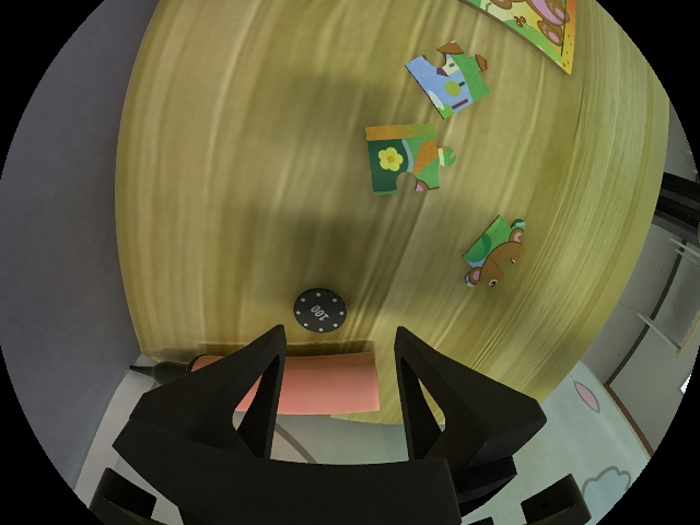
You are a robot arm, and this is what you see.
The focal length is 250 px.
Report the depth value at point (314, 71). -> 11.3 cm.
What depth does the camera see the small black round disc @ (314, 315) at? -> 17.7 cm.
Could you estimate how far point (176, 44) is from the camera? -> 9.3 cm.
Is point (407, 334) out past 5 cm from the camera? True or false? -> True.
